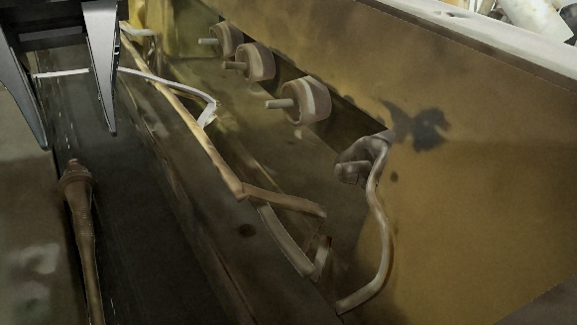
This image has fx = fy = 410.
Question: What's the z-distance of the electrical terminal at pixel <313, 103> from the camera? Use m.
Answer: 0.380

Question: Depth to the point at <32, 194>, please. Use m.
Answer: 0.270

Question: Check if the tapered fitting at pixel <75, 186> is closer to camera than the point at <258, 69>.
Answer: yes

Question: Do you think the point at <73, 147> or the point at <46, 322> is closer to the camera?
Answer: point at <46, 322>

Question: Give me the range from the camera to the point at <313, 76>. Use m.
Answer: 0.278

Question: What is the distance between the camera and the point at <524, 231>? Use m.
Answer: 0.169

